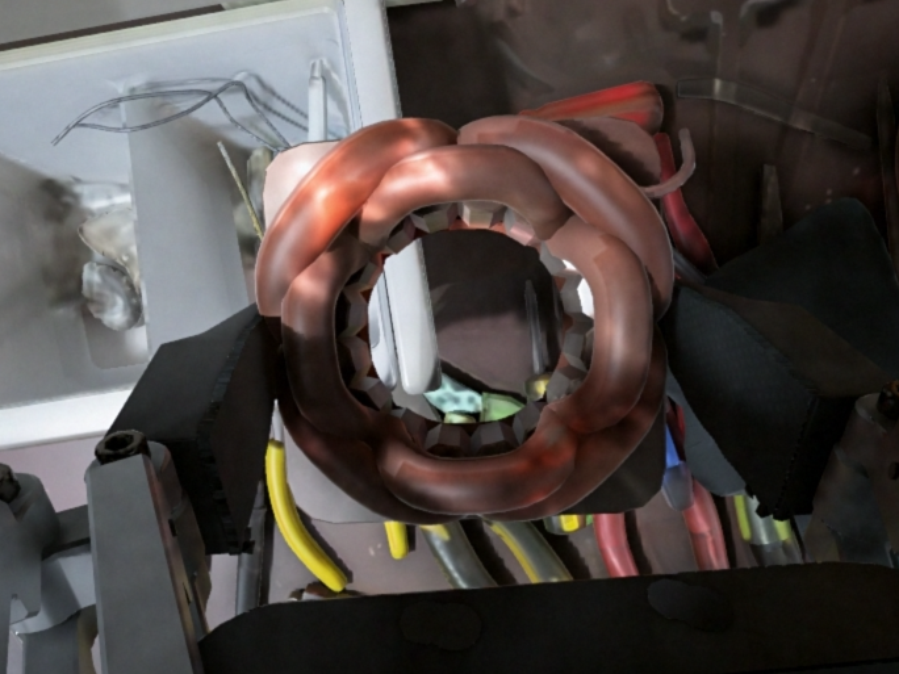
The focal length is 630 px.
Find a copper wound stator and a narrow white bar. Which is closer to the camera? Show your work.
Copper wound stator: at (607, 460), depth ≈ 10.7 cm
Narrow white bar: at (320, 114), depth ≈ 23.4 cm
Comparison: 10.7 < 23.4
Closer: copper wound stator
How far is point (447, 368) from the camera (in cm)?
29.4
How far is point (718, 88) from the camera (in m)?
0.278
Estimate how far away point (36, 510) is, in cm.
6.7
